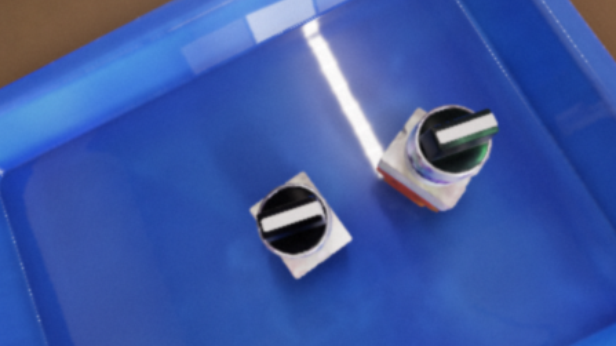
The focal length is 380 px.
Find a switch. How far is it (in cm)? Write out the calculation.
Location: (291, 208)
Edge pixels: (267, 247), (327, 204)
Apparent size = sqrt((327 - 267)**2 + (247 - 204)**2) = 74 px
Physical size ~ 2.7 cm
Distance = focal length * physical size / apparent size = 380 * 2.7 / 74 = 13.9 cm
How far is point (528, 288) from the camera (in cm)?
18.6
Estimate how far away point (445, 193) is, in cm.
16.2
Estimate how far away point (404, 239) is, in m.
0.195
